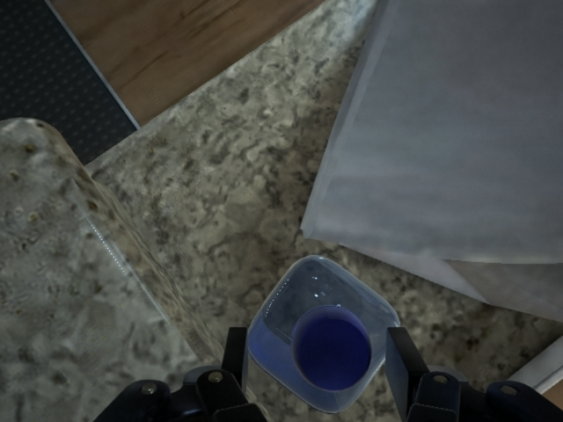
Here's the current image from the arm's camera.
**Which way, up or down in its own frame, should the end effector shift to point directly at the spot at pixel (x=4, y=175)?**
up

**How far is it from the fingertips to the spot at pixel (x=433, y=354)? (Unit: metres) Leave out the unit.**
0.190

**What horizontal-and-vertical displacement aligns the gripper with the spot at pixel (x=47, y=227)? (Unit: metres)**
0.132 left, 0.035 up

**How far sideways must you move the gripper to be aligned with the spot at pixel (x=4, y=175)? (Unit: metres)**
0.154 left

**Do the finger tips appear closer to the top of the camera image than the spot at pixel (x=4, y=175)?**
no

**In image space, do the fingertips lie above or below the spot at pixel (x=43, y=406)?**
above

